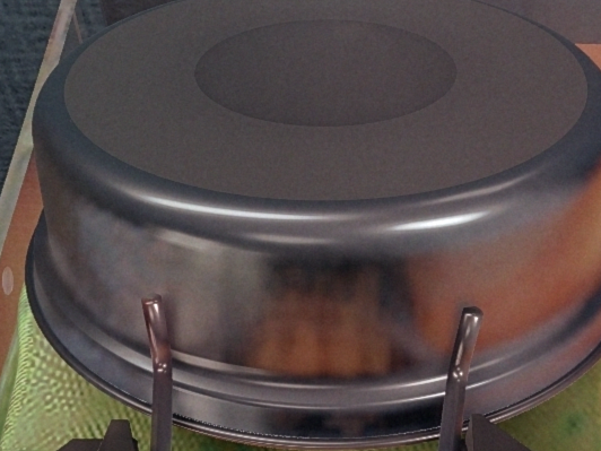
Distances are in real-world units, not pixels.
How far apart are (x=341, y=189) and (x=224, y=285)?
0.018 meters

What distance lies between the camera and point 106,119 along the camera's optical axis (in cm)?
12.6

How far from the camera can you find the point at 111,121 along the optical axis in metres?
0.126

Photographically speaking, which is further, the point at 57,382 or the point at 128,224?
the point at 57,382

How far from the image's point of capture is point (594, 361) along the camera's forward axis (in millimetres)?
126

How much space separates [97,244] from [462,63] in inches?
2.39

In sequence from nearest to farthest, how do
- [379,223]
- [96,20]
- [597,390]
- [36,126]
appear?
[379,223] → [36,126] → [597,390] → [96,20]

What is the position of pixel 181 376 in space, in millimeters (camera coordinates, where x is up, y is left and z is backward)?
(-19, 15, -118)

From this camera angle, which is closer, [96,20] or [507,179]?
[507,179]

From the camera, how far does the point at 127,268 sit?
0.116 meters

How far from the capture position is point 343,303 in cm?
10.9

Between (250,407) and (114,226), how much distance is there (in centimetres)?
2.8

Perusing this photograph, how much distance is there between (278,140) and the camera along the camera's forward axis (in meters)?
0.120

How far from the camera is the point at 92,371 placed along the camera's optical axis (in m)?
0.126

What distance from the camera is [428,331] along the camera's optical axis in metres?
0.113

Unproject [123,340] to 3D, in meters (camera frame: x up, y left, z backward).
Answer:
(-0.015, 0.023, -0.123)

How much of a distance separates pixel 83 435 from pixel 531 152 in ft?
0.268

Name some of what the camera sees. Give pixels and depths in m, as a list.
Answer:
- silver metal pot [226,268]: 0.109 m
